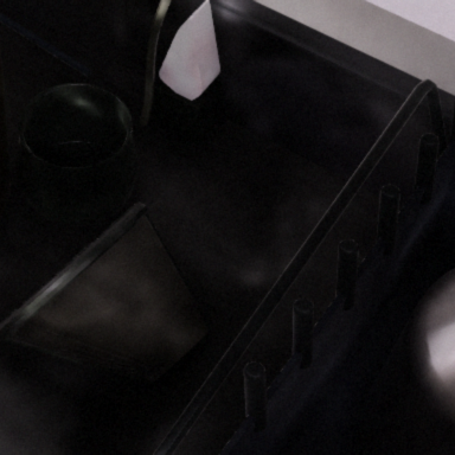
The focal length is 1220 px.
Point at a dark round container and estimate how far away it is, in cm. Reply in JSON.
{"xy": [63, 125], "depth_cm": 81.8}
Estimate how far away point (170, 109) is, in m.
0.82
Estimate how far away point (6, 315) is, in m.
0.75
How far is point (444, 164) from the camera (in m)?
0.68
